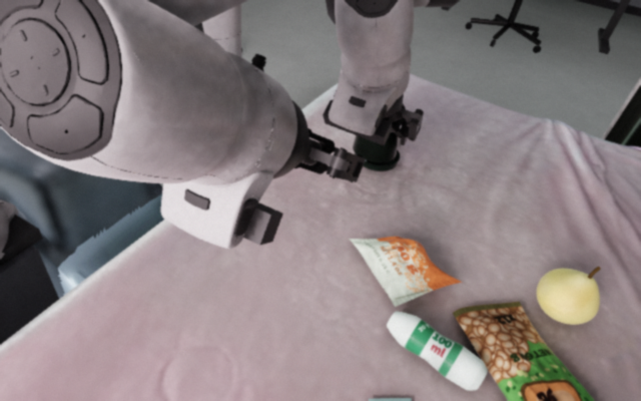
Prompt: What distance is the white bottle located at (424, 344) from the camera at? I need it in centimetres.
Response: 48.6 centimeters

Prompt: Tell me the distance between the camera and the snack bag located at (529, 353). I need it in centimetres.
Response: 49.9 centimeters

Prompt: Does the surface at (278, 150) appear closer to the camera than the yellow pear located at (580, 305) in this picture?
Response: Yes

